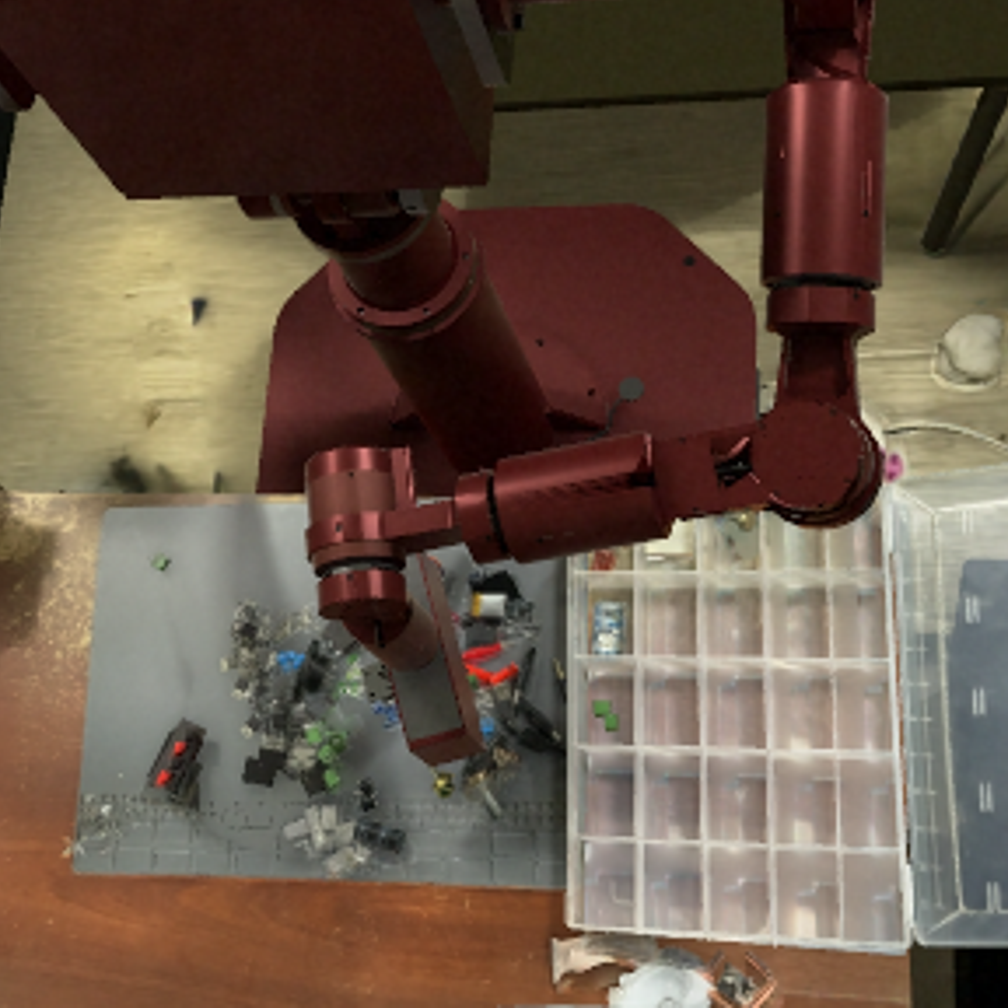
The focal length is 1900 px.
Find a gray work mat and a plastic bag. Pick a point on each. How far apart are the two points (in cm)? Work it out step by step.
Gray work mat: pixel (526, 845), depth ~ 147.1 cm
Plastic bag: pixel (572, 950), depth ~ 141.7 cm
Offset across the image ~ 7.0 cm
Depth offset = 147.1 - 141.7 = 5.4 cm
Straight-line distance = sqrt(offset across the image**2 + depth offset**2) = sqrt(7.0**2 + 5.4**2) = 8.8 cm
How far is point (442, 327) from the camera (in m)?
1.710
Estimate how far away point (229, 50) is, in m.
1.240
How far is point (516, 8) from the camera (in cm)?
123.3
